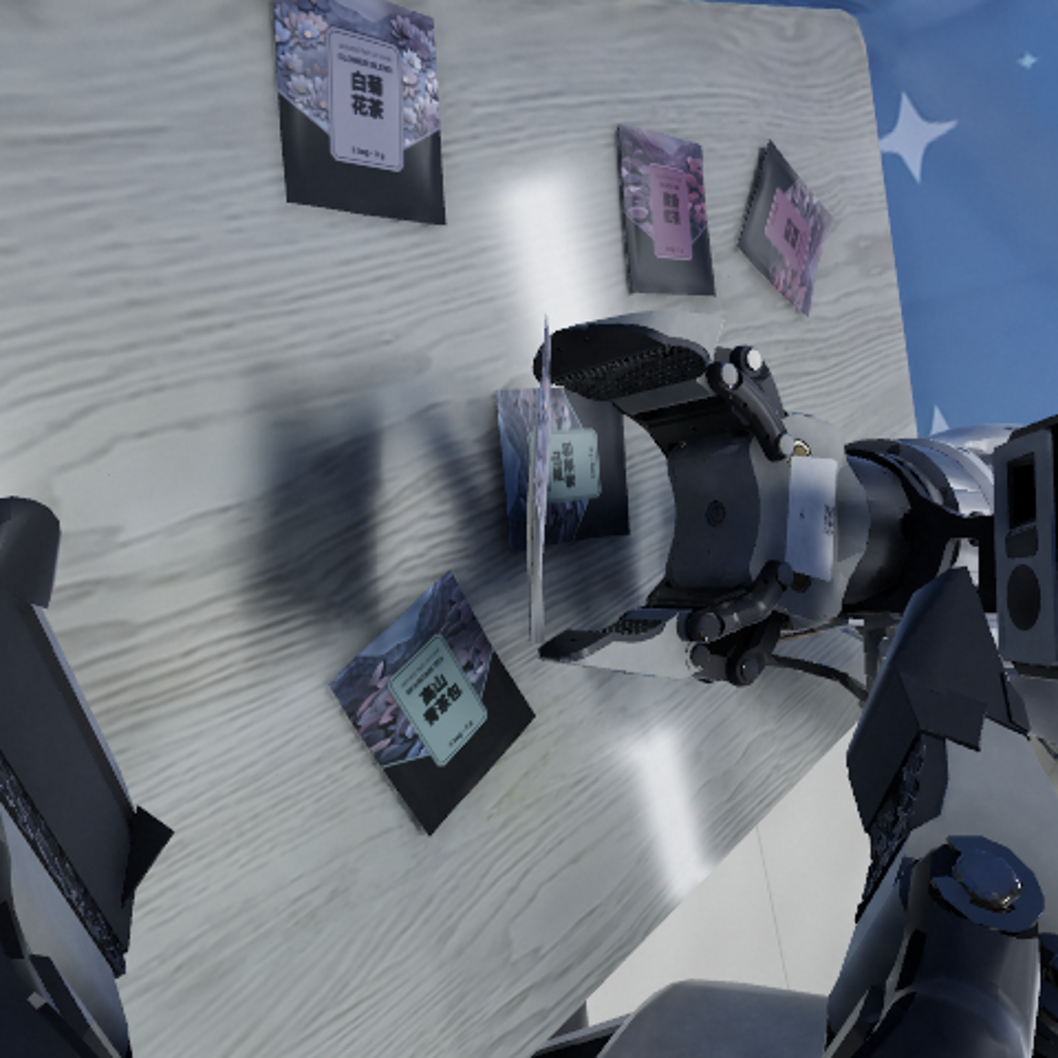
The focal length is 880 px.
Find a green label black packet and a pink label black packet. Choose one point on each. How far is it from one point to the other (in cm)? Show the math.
Green label black packet: at (422, 679), depth ~ 38.7 cm
Pink label black packet: at (666, 166), depth ~ 49.4 cm
Gap in the image plane ~ 30.2 cm
Depth gap = 49.4 - 38.7 = 10.7 cm
Total distance = sqrt(gap in the image plane**2 + depth gap**2) = sqrt(30.2**2 + 10.7**2) = 32.0 cm
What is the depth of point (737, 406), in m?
0.278
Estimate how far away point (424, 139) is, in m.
0.385
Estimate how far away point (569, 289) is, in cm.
45.3
